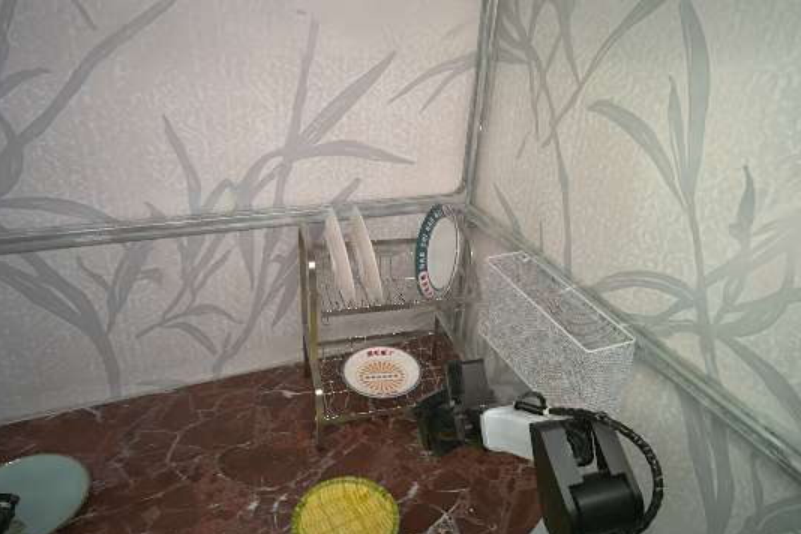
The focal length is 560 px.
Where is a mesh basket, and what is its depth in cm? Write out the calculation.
Position in the image: (536, 389)
Edge pixels: (520, 377), (582, 297)
Size in the image = sqrt((582 - 520)**2 + (377 - 297)**2) = 101 px
Real size ~ 19.4 cm
Distance = focal length * real size / size in the image = 560 * 19.4 / 101 = 107.6 cm
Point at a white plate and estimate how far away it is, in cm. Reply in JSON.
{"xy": [432, 242], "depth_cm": 119.5}
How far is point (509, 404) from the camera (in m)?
0.824
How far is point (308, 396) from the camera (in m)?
1.255
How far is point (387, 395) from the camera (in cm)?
117.6
